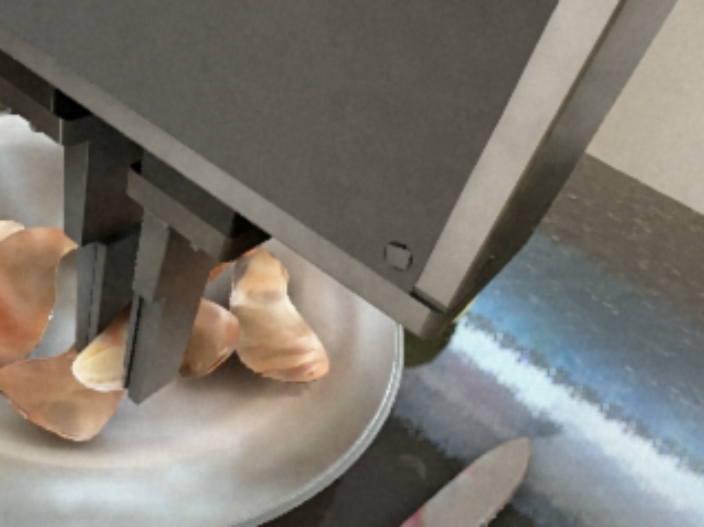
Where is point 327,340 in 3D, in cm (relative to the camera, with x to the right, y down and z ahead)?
(-0.9, 2.9, 25.1)

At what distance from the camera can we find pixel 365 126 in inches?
3.60

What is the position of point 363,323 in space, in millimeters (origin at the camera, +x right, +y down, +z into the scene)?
(4, 23, 259)

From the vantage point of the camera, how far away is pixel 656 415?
0.322 meters

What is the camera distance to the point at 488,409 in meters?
0.290

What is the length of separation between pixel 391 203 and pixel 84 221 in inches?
3.48

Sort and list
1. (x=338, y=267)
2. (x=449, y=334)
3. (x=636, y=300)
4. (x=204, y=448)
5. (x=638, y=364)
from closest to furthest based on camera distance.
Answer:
1. (x=338, y=267)
2. (x=204, y=448)
3. (x=449, y=334)
4. (x=638, y=364)
5. (x=636, y=300)

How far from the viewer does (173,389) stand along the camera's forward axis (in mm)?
236

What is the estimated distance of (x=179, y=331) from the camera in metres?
0.171

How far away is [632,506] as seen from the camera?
272mm

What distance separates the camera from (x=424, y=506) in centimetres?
23.3

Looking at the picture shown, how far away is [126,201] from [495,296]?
0.238m

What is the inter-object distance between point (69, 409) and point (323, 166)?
0.478 feet

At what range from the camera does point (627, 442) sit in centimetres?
30.1

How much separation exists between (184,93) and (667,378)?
1.030ft

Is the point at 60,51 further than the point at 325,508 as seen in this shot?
No

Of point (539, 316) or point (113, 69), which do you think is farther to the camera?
point (539, 316)

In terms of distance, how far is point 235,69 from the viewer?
0.325ft

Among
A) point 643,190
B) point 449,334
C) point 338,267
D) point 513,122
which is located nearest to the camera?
point 513,122

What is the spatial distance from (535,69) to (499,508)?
201 mm

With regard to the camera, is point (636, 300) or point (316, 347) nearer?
point (316, 347)

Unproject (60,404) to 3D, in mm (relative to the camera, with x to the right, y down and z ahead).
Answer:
(-90, 44, 200)

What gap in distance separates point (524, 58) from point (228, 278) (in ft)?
0.746
